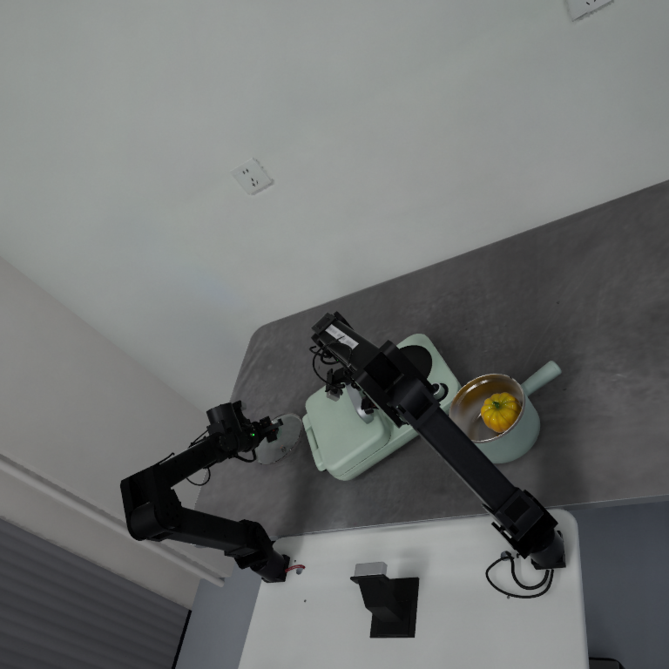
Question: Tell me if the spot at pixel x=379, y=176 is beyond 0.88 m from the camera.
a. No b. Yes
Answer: b

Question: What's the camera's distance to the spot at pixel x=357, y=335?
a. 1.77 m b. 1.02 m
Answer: b

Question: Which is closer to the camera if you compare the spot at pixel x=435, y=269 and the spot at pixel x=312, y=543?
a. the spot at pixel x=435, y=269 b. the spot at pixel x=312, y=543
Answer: b

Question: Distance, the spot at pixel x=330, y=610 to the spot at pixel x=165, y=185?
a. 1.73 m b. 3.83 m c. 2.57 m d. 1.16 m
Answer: d

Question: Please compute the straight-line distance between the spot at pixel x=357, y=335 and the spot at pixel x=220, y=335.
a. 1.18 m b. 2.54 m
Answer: a

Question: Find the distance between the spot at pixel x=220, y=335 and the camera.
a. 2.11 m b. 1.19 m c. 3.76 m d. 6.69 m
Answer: a

